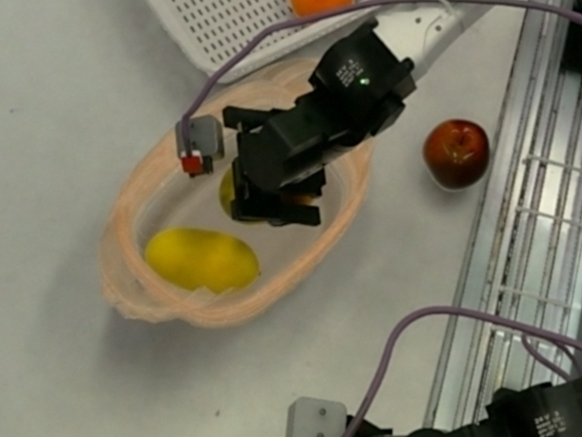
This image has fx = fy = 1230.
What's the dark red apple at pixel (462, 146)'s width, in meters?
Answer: ~0.08 metres
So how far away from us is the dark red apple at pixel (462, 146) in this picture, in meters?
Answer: ~1.36 metres
